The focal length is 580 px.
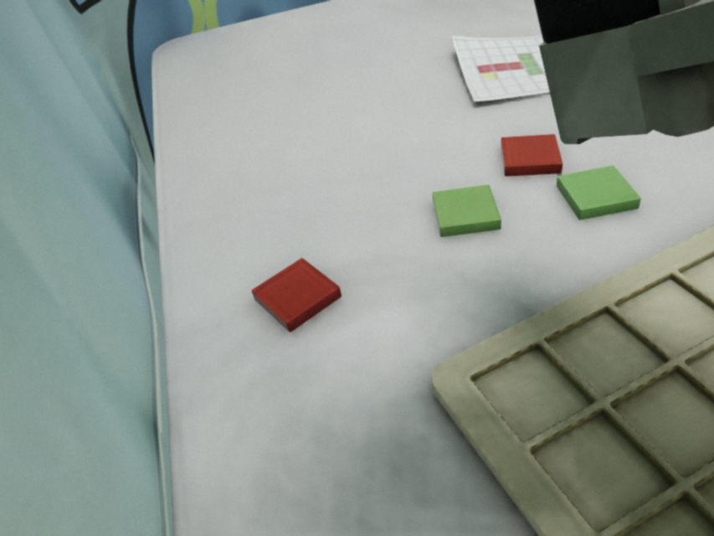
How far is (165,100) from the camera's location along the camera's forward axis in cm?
36.8

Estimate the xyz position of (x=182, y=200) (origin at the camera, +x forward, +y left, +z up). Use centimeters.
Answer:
(28.7, 8.6, 3.3)

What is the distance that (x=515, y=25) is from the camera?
0.377 metres

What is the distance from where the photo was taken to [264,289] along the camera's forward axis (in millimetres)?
224

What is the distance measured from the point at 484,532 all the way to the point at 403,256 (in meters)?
0.112

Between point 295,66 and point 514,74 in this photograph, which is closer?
point 514,74

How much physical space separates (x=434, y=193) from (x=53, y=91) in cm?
16.5

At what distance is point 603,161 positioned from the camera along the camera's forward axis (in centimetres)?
26.3

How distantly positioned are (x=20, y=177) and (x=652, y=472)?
0.188 metres

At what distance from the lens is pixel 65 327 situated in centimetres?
14.8

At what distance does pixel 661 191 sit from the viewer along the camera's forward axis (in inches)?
9.53

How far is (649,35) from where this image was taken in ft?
0.306

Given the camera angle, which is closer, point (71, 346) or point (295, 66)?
point (71, 346)

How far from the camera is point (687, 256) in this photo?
20.4cm

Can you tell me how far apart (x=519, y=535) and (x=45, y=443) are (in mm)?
115

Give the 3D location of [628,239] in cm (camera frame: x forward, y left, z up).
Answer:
(22.4, -10.5, 1.1)

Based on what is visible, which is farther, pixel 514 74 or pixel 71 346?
pixel 514 74
